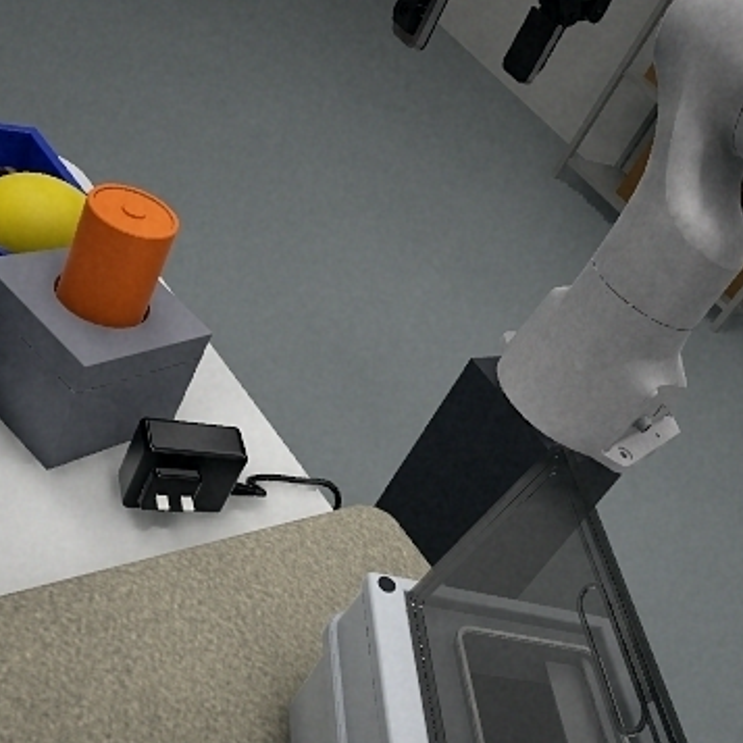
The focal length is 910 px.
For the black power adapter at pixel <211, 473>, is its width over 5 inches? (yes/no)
no
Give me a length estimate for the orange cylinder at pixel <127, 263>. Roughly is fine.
about 3 inches
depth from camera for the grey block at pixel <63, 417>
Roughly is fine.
about 19 inches
